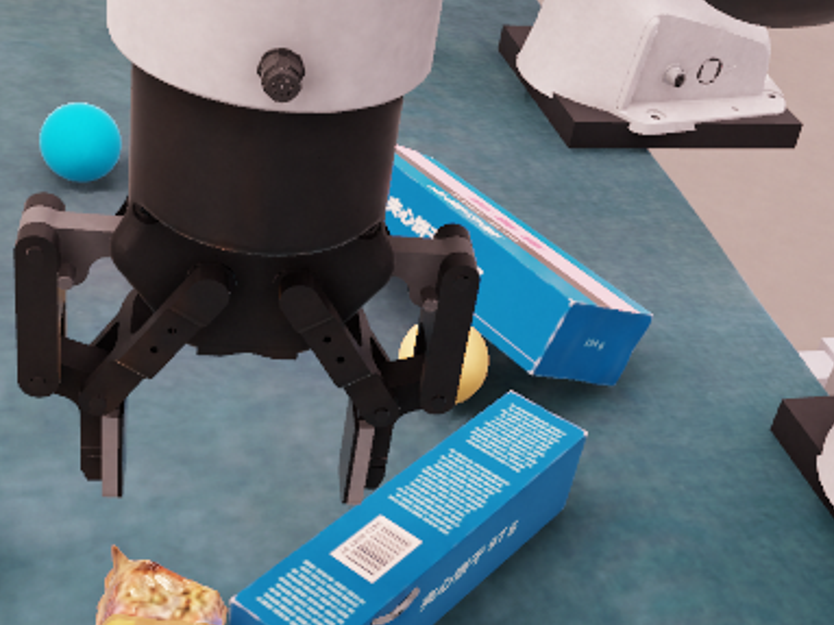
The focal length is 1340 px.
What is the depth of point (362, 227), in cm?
37.9
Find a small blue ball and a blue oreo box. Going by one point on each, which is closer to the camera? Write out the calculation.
Small blue ball: at (75, 153), depth ≈ 83.4 cm
Blue oreo box: at (497, 462), depth ≈ 63.6 cm
Comparison: 63.6 < 83.4
Answer: blue oreo box
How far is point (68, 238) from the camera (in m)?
0.390
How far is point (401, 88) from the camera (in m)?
0.348
